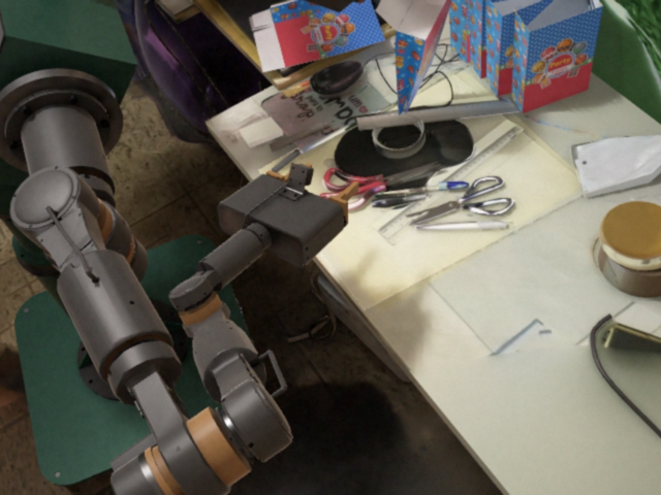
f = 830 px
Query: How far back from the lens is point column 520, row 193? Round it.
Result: The depth is 133 cm.
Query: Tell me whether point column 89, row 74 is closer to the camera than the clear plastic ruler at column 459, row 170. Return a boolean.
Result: true
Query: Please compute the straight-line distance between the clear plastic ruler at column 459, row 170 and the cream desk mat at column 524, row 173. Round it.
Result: That's roughly 10 cm.
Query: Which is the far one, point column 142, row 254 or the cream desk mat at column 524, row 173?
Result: The cream desk mat at column 524, row 173 is further away.
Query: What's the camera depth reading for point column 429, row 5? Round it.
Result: 122 cm or so.
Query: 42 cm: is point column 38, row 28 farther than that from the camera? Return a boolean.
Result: true
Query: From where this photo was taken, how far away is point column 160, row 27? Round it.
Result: Roughly 231 cm.
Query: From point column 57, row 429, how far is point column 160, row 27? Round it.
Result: That's roughly 113 cm.
